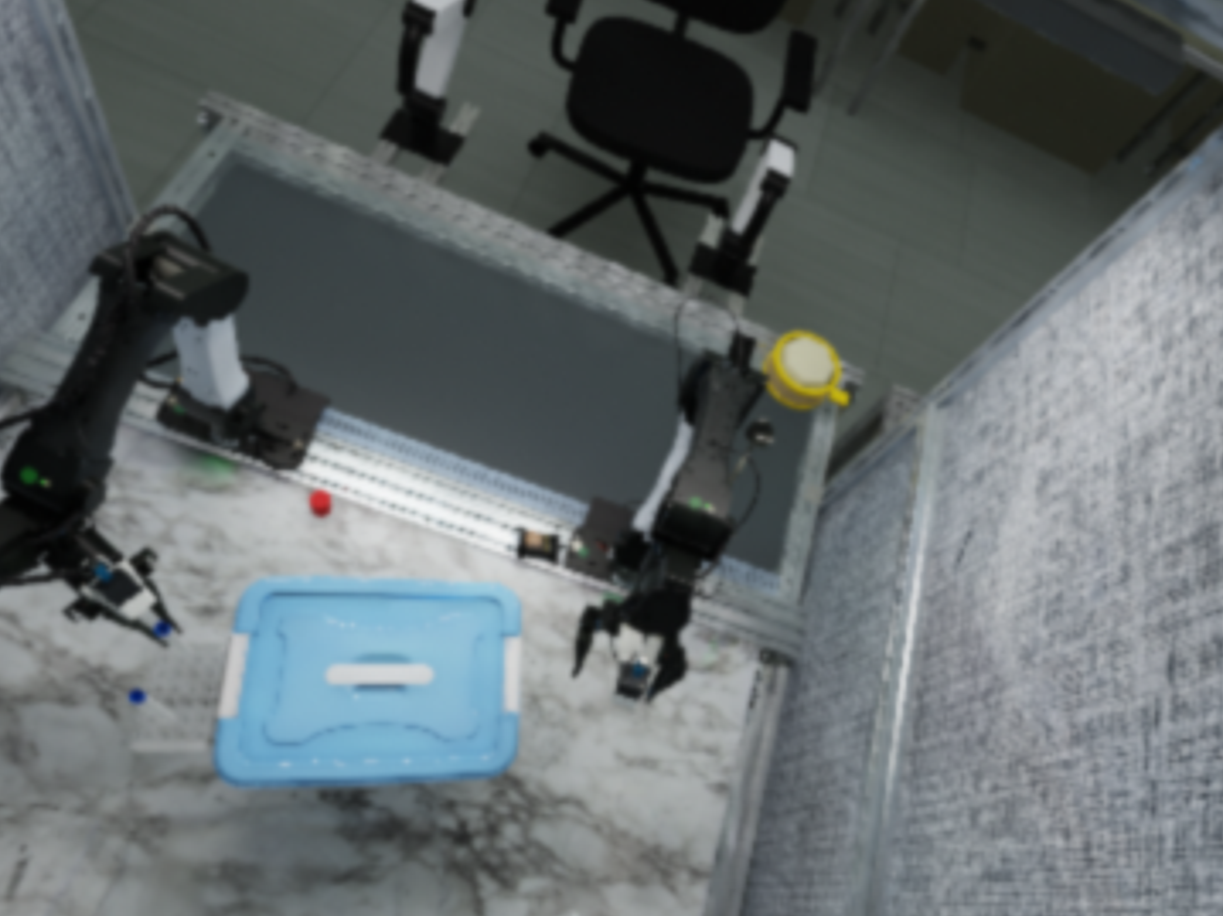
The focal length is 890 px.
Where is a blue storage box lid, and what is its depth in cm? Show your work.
Position in the image: (301, 703)
Edge pixels: (366, 579), (366, 785)
Apparent span = 785 - 579 = 206 px
Physical span ≈ 24.2 cm
Distance from the camera = focal length × physical span / apparent span = 890 × 24.2 / 206 = 104.6 cm
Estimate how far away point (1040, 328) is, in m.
1.096
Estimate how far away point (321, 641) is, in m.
1.065
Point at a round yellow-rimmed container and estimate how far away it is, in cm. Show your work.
Position in the image: (798, 376)
Edge pixels: (800, 334), (808, 408)
Apparent span = √((808 - 800)² + (408 - 334)²) = 74 px
Physical span ≈ 13.8 cm
Distance from the camera = focal length × physical span / apparent span = 890 × 13.8 / 74 = 166.0 cm
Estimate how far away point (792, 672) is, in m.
1.472
